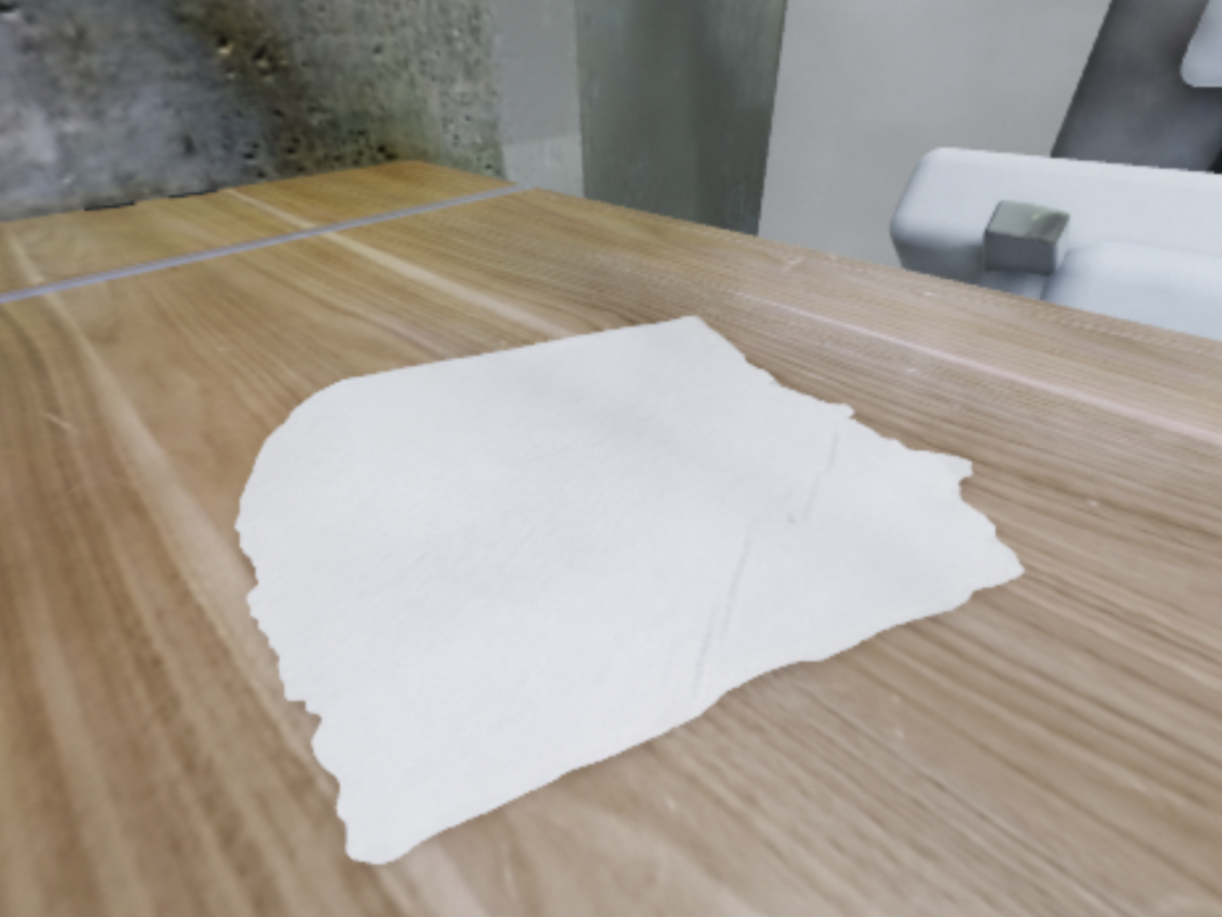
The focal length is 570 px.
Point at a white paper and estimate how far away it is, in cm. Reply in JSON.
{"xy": [504, 644], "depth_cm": 14.2}
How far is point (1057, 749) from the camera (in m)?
0.122
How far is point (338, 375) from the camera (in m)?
0.259
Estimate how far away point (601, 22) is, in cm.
82.1
